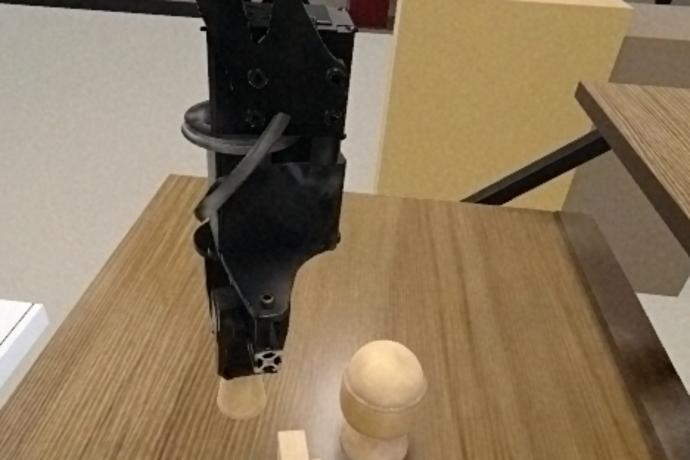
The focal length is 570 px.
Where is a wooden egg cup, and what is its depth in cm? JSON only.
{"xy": [373, 448], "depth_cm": 33.7}
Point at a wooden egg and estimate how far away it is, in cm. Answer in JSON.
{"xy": [367, 378], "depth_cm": 30.2}
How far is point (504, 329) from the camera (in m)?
0.444
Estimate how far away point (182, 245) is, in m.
0.519
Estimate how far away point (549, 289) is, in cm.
48.6
